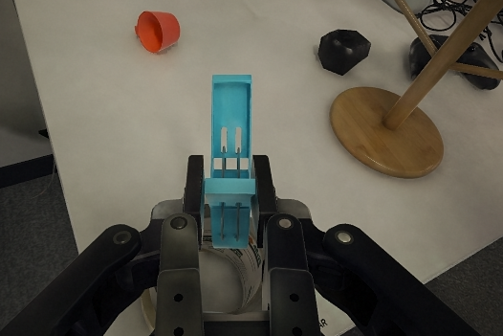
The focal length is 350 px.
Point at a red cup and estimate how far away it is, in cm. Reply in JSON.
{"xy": [151, 25], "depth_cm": 53.7}
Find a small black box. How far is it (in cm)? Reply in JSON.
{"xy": [355, 50], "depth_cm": 53.6}
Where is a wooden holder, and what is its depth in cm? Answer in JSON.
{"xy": [392, 145], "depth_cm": 47.2}
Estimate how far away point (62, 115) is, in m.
0.429
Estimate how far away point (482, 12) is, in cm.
35.0
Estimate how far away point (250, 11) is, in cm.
64.4
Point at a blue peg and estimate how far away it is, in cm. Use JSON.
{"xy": [227, 199], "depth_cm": 15.8}
